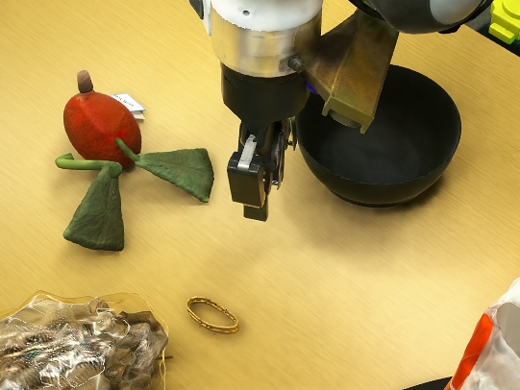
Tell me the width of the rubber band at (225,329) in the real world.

2.6 centimetres

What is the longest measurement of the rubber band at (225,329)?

5.6 centimetres

